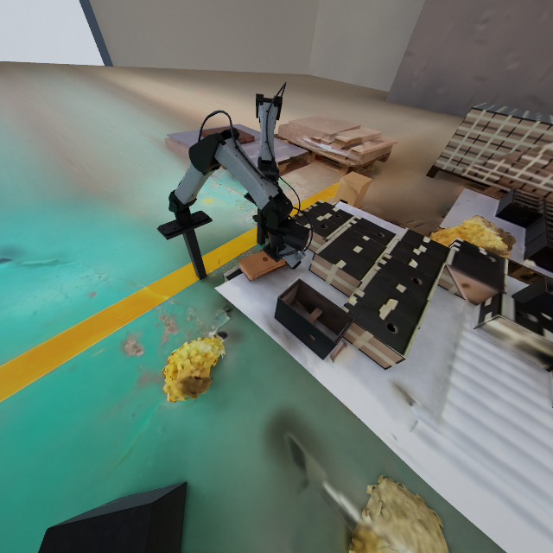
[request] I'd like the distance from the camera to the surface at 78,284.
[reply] roughly 1002 millimeters
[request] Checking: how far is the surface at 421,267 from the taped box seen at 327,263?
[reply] roughly 383 millimeters
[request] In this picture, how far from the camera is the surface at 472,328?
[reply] roughly 753 millimeters
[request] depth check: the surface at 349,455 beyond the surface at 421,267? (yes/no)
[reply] no
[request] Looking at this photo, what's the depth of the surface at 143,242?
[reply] roughly 1243 millimeters
